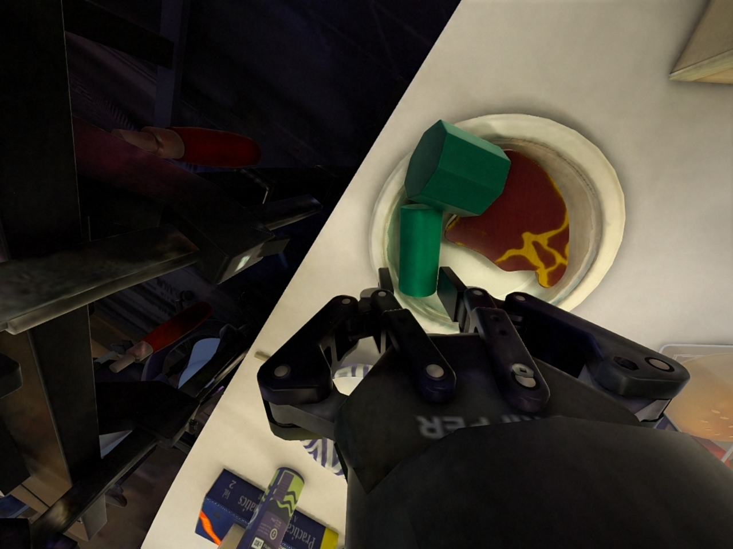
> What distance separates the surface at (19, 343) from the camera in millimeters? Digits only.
87
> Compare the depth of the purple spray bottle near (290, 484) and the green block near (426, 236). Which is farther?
purple spray bottle
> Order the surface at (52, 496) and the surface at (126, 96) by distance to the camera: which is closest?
surface at (52, 496)
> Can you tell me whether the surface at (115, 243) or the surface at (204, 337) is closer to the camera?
surface at (115, 243)
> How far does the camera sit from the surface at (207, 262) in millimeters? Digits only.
106
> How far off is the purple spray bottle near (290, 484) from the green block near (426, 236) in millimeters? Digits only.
424
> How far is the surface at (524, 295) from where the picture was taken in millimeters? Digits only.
118
